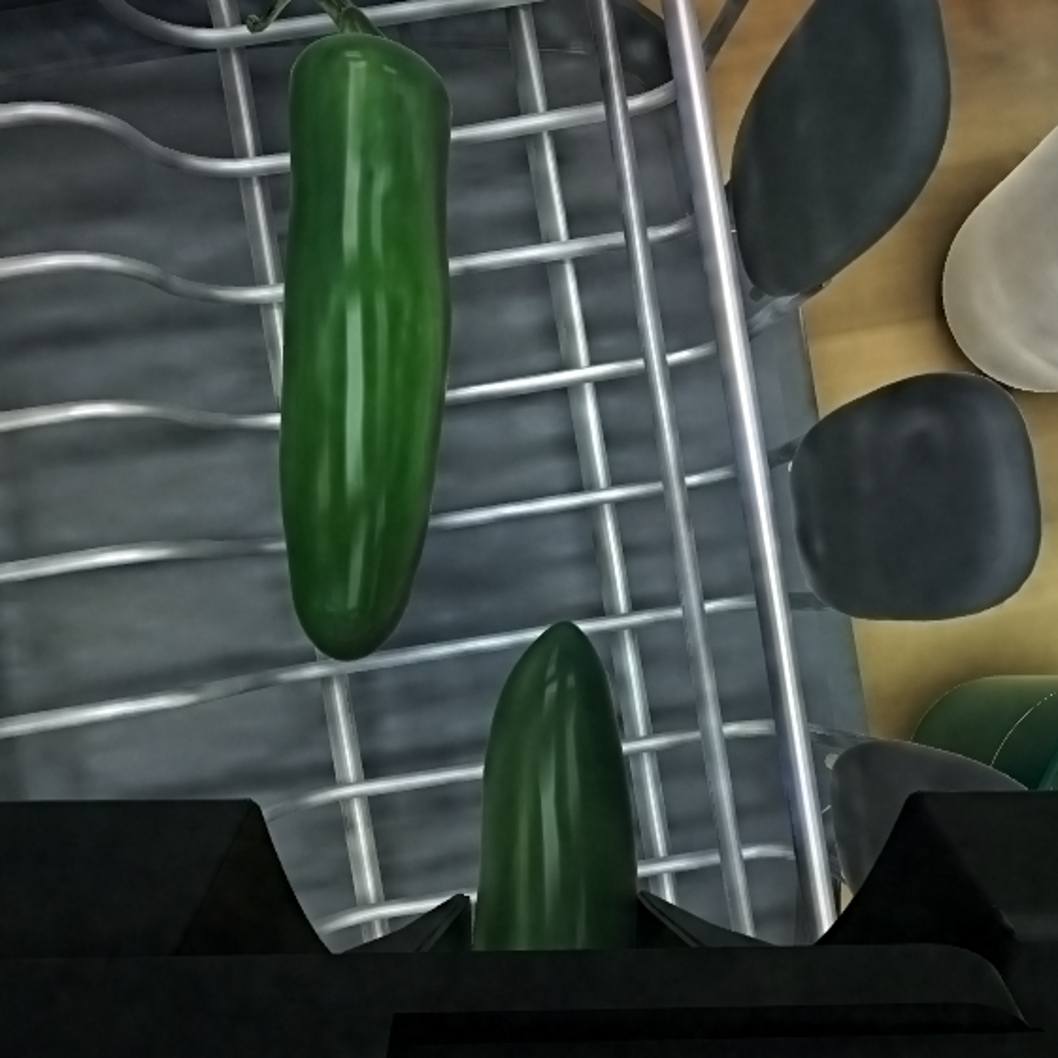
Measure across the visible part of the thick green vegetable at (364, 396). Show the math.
Physical span ≈ 12.6 cm
Edge pixels: (357, 659), (375, 26)
Span in pixels = sqrt((375 - 357)^2 + (659 - 26)^2) = 633 px
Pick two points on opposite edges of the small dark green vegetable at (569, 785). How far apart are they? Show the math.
Physical span ≈ 2.6 cm
Edge pixels: (482, 785), (628, 785)
Span in pixels = 628 - 482 = 146 px
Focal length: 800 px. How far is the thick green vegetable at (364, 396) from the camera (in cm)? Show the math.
Depth = focal length * physical span / span in pixels = 800 * 12.6 / 633 = 15.9 cm
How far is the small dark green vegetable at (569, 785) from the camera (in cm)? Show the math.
Depth = focal length * physical span / span in pixels = 800 * 2.6 / 146 = 14.2 cm
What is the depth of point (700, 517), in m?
0.226
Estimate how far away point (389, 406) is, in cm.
16.3
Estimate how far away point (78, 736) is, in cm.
21.5
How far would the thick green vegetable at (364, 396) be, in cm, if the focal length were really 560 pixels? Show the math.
Depth = focal length * physical span / span in pixels = 560 * 12.6 / 633 = 11.1 cm
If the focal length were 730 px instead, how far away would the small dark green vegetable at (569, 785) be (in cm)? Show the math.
Depth = focal length * physical span / span in pixels = 730 * 2.6 / 146 = 13.0 cm
